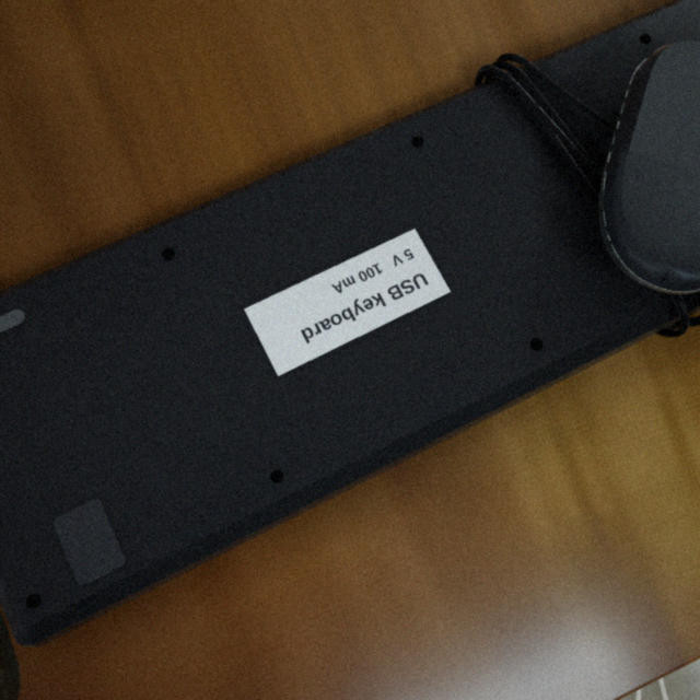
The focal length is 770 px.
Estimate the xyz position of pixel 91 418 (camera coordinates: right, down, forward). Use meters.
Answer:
(-0.097, 0.026, 0.286)

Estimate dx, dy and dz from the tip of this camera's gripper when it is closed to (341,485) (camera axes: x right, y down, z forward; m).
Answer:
(-0.006, 0.016, 0.197)

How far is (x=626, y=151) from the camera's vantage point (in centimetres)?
28.6

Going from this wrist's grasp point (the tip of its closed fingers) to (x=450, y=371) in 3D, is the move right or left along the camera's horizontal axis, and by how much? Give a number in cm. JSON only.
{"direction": "right", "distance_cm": 3.6}

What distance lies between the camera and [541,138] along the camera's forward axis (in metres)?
0.323

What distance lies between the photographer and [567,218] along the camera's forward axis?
0.314m

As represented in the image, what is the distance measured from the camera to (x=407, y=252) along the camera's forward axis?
0.307m

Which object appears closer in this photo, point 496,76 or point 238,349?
point 238,349

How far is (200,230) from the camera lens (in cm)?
30.6

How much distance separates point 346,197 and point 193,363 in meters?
0.091

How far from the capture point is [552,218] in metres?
0.314

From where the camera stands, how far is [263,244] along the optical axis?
0.306 m

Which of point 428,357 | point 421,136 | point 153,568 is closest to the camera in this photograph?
point 153,568

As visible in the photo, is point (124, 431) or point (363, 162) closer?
point (124, 431)

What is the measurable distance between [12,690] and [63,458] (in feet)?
0.640

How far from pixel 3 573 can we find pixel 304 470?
0.112 metres

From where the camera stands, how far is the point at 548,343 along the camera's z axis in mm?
301

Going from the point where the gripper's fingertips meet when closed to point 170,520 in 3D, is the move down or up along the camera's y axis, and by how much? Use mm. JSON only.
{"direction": "down", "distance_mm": 27}

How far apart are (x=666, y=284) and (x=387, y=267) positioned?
0.340ft

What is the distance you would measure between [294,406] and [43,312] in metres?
0.104

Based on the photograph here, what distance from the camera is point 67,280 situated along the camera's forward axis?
29.8 centimetres

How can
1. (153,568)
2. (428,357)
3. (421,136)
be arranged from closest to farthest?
1. (153,568)
2. (428,357)
3. (421,136)

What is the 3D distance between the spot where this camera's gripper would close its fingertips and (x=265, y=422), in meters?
0.198

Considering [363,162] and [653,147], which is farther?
[363,162]

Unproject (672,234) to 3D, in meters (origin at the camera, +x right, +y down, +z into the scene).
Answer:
(0.116, -0.041, 0.275)

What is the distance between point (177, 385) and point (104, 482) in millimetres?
44

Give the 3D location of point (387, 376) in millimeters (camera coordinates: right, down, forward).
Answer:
(15, 10, 295)
